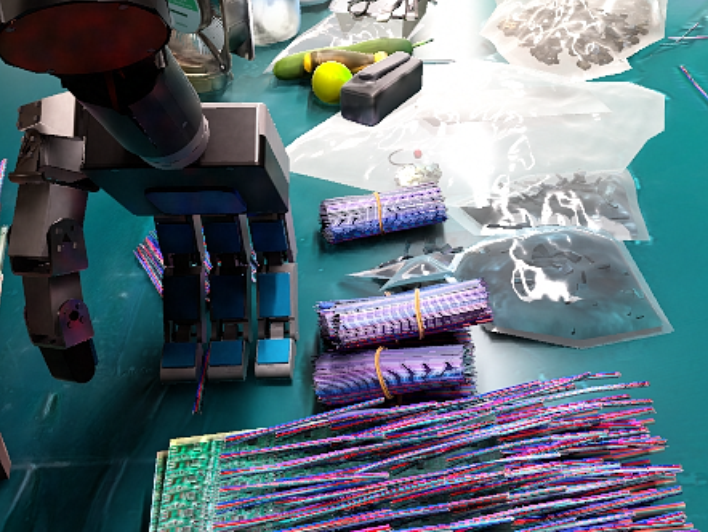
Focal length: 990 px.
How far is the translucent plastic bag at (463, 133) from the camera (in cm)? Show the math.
Actual size ≈ 34.7 cm
Edges: (304, 133), (658, 133)
Size in pixels = 658 - 304 = 354 px
Distance = focal length × actual size / size in pixels = 990 × 34.7 / 354 = 97.0 cm
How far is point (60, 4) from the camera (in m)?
0.37
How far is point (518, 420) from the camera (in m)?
0.59
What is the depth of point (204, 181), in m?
0.57
